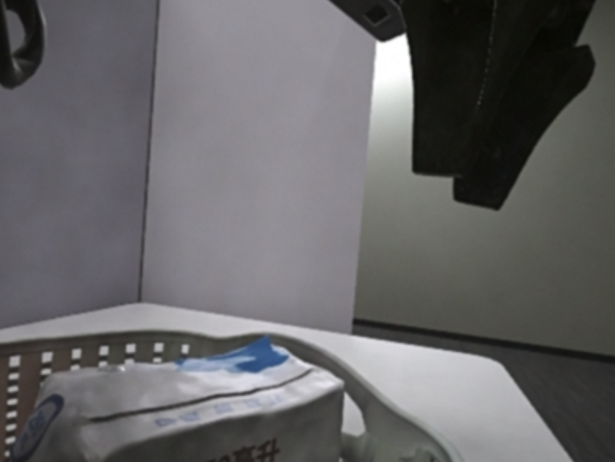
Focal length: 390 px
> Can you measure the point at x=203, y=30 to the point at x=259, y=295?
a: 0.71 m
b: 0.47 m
b
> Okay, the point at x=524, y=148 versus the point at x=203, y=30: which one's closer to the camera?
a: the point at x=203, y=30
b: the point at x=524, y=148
b
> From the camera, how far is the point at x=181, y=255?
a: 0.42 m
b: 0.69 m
b
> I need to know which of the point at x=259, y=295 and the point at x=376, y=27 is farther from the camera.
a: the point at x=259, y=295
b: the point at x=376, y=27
a
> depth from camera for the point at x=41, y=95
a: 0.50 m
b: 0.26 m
a
